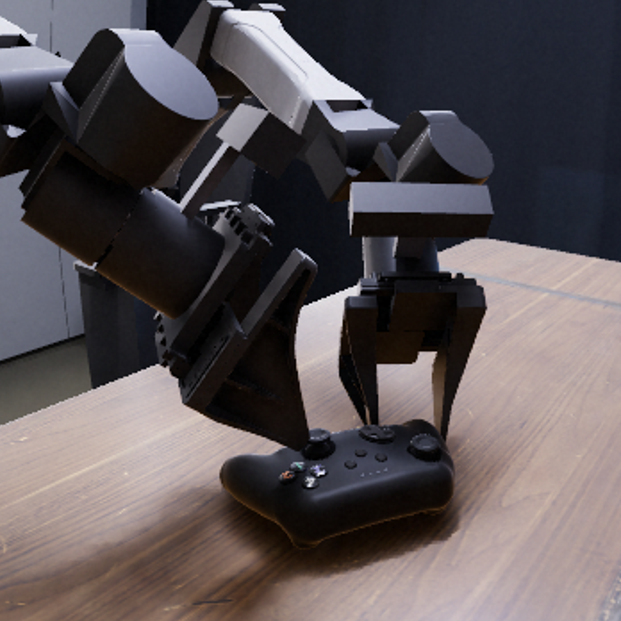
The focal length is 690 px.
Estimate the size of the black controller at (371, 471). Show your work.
True size: about 13.3 cm
Edge pixels: (246, 506), (449, 451)
Size in pixels = sqrt((449 - 246)^2 + (506 - 451)^2) = 210 px
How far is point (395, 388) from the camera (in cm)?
60.9
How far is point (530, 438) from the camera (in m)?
0.528
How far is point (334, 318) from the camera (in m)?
0.776
